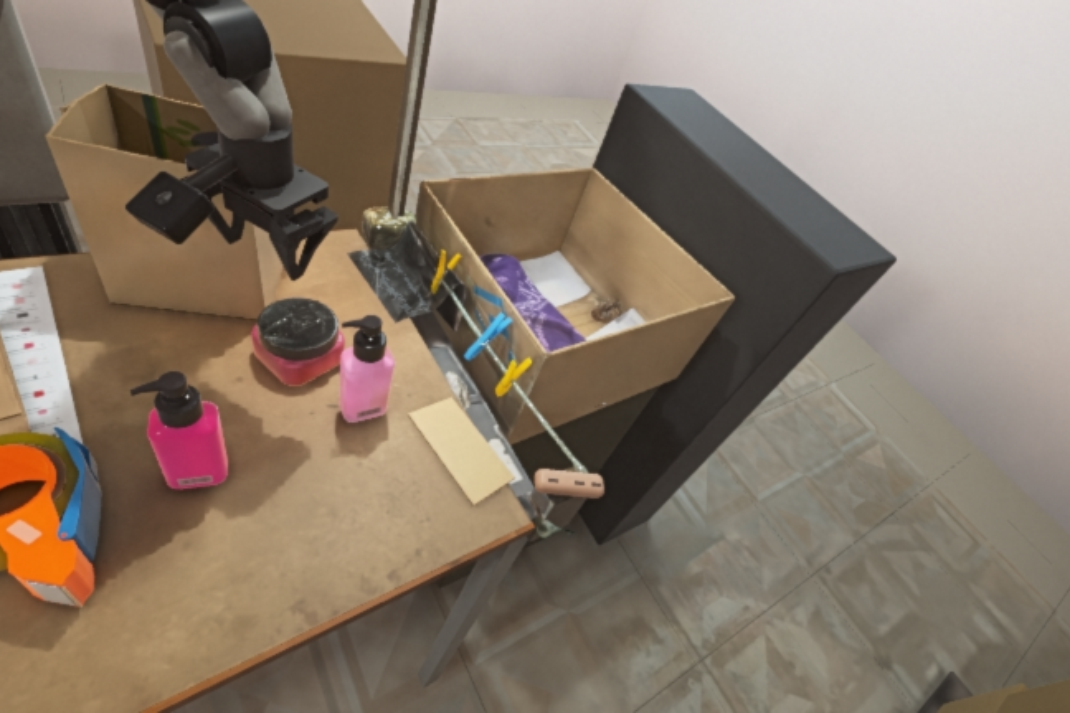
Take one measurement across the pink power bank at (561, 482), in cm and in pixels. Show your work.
Physical size ≈ 8.8 cm
Opposite edges: (535, 480), (604, 487)
Size in pixels = √((604 - 535)² + (487 - 480)²) = 69 px
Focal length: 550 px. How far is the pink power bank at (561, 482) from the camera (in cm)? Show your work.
Distance = focal length · physical size / size in pixels = 550 · 8.8 / 69 = 70.1 cm
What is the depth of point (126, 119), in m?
0.642
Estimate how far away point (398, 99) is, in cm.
193.8
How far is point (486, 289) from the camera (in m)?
0.863
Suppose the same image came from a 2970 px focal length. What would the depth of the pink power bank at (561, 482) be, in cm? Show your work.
Distance = focal length · physical size / size in pixels = 2970 · 8.8 / 69 = 378.8 cm
